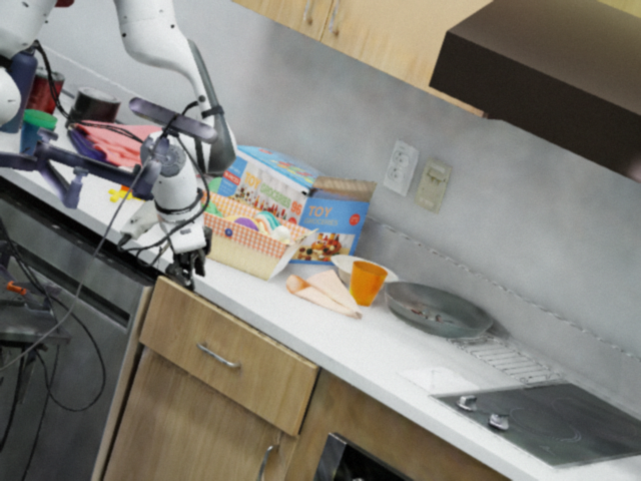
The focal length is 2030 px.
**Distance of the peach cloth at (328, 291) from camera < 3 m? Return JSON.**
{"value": false}

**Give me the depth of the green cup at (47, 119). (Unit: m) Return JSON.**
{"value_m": 4.71}

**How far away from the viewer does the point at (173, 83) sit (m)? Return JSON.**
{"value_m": 5.09}

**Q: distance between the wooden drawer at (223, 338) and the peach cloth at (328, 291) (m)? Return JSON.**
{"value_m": 0.28}

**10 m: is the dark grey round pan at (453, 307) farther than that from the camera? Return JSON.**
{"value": false}

